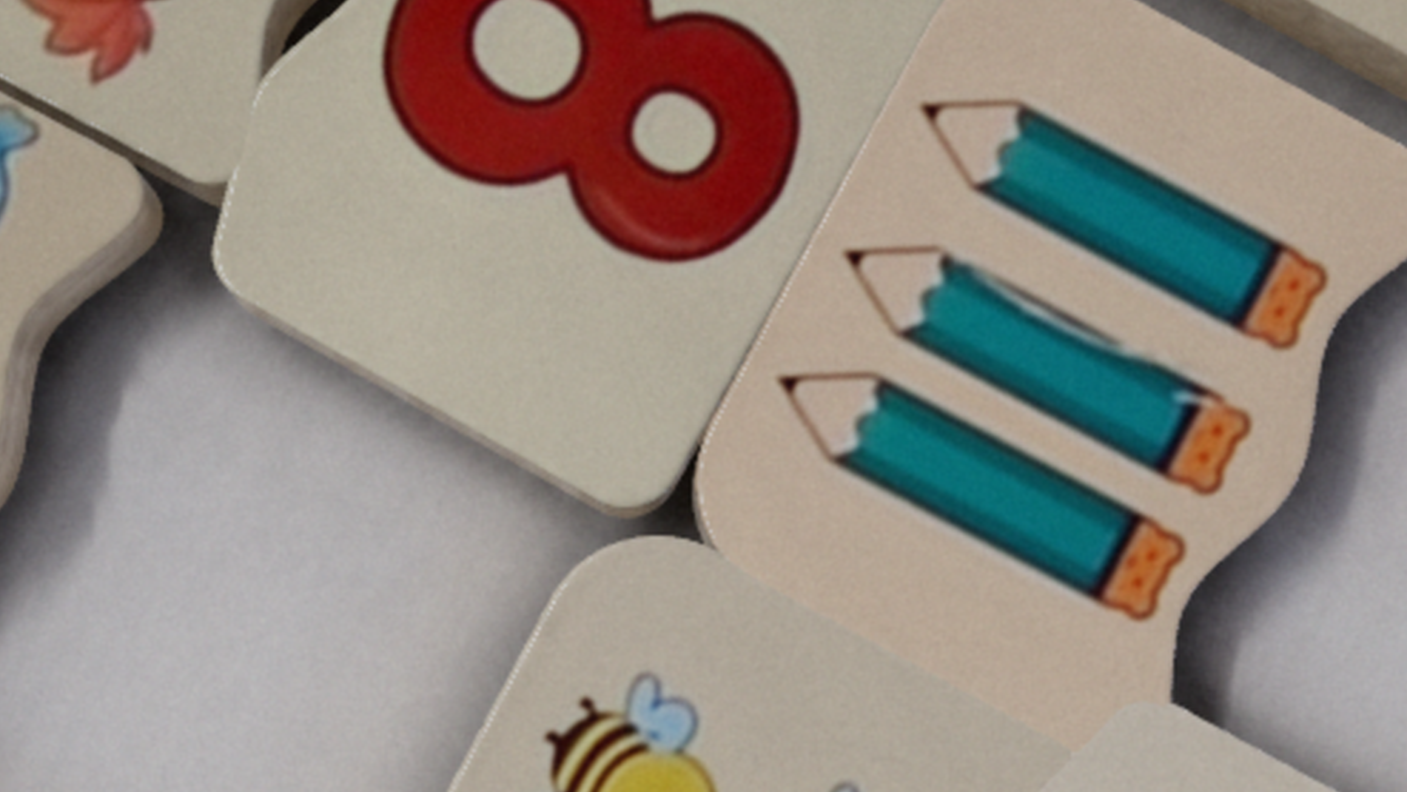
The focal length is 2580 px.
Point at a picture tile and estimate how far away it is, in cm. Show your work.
Pixel: (1026, 502)
Endpoints: (894, 655), (1227, 50)
Apparent span = sqrt((1227 - 894)^2 + (655 - 50)^2) = 691 px
Physical span ≈ 3.5 cm
Distance = focal length * physical span / apparent span = 2580 * 3.5 / 691 = 13.1 cm
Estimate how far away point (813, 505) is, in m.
0.131
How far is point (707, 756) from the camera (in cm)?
13.0
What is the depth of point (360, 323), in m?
0.130
